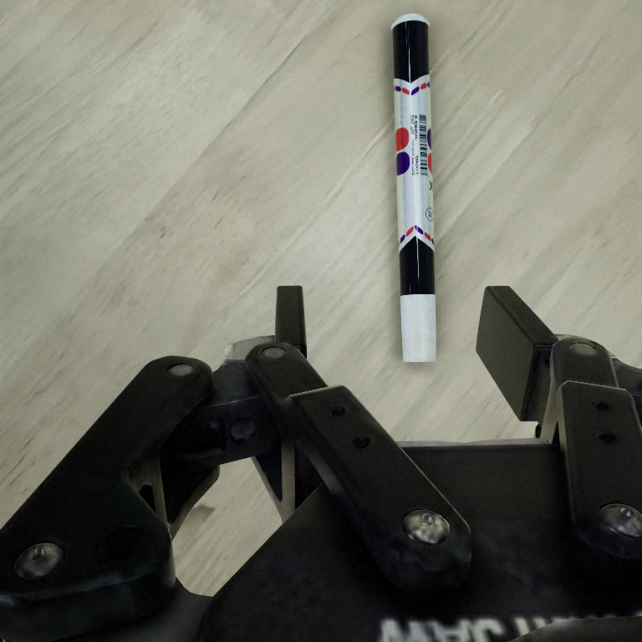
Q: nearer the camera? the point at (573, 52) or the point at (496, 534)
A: The point at (496, 534) sits closer.
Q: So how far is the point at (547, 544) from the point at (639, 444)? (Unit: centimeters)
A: Somewhere around 2.3 cm.
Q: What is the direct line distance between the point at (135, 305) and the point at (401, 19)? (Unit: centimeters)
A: 16.3 cm
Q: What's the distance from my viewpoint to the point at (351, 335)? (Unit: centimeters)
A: Approximately 25.5 cm.
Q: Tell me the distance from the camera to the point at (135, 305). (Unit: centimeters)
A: About 25.1 cm from the camera.
